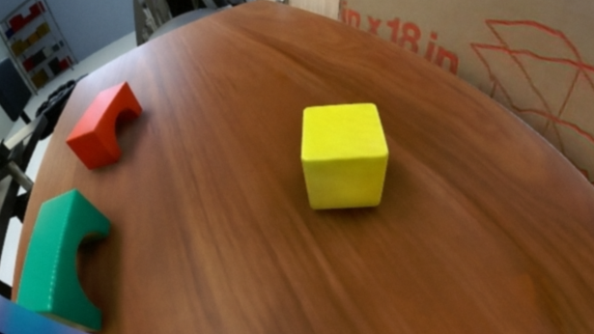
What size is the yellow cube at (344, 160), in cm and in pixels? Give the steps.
Physical span ≈ 3.9 cm
Opposite edges: (342, 105), (347, 207)
Span in the image = √((347 - 342)² + (207 - 105)²) = 102 px
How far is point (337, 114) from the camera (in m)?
0.095
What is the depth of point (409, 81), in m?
0.151
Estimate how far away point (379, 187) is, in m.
0.090
